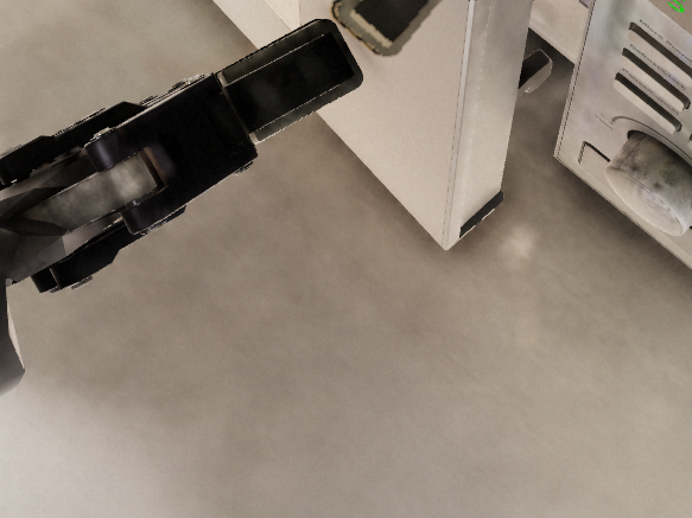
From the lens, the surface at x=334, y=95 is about 32 inches away.
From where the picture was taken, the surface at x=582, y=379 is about 36 inches away.
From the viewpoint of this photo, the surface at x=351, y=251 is 37 inches away.
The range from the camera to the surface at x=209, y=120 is 31 inches.
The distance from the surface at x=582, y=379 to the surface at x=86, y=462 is 6 inches.
